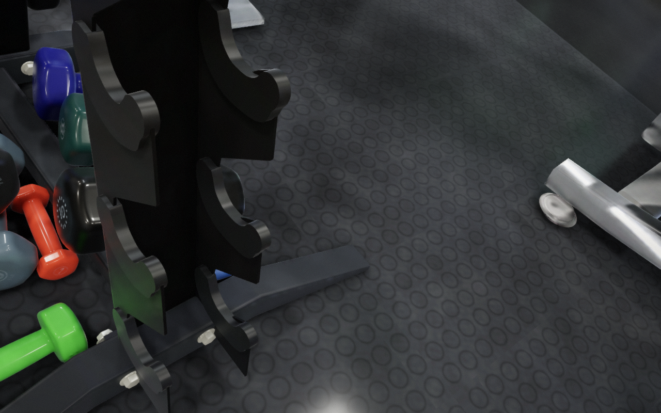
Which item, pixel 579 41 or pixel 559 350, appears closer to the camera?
pixel 559 350

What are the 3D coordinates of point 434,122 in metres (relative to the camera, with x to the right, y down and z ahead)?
(0.197, -0.159, 1.032)

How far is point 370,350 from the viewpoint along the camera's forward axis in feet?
2.274

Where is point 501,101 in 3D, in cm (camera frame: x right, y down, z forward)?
(36.0, -22.1, 114.5)

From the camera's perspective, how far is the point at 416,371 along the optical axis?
0.694 metres

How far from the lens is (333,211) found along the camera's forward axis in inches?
32.33

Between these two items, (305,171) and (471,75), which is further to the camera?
(471,75)

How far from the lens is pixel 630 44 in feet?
4.982

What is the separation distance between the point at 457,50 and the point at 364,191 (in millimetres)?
539

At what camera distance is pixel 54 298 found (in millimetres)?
620

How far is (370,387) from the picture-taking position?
0.662 metres

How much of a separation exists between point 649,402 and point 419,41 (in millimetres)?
817

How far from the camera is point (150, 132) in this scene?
31.3 centimetres

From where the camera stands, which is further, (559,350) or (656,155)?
(656,155)

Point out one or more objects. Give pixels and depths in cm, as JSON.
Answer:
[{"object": "orange dumbbell", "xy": [53, 254], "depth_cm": 60.8}]

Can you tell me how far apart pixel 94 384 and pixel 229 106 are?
1.021 ft

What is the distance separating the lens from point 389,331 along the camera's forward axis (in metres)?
0.718

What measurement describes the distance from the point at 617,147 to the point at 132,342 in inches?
41.81
